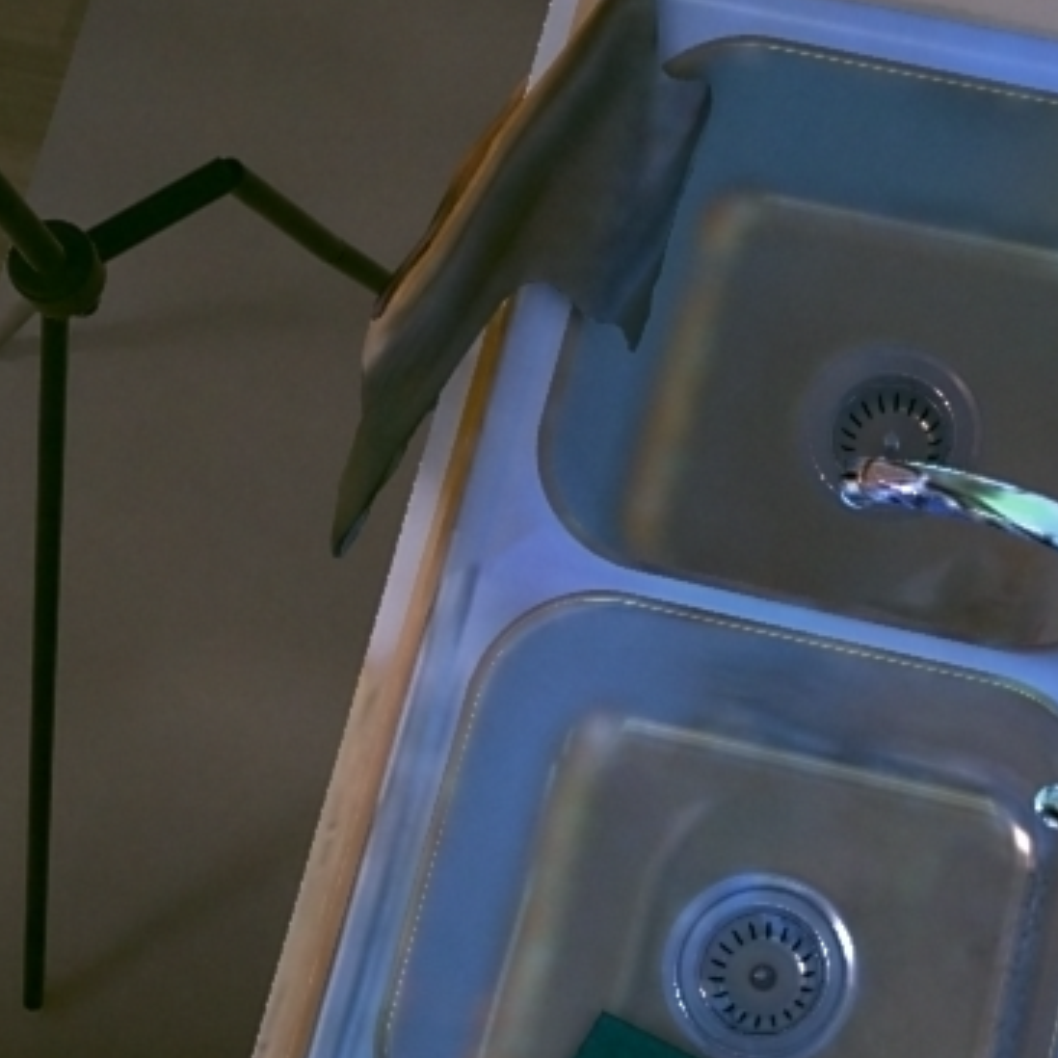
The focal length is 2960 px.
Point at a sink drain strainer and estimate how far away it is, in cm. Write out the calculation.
Location: (744, 992)
Opposite edges: (700, 974), (823, 974)
Size in pixels = 823 - 700 = 123 px
True size ≈ 8.3 cm
Depth = focal length · true size / size in pixels = 2960 · 8.3 / 123 = 199.7 cm
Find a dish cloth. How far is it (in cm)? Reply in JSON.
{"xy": [556, 174], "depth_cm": 189.8}
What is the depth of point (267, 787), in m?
2.860
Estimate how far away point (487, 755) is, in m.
1.874
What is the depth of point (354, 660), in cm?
288.9
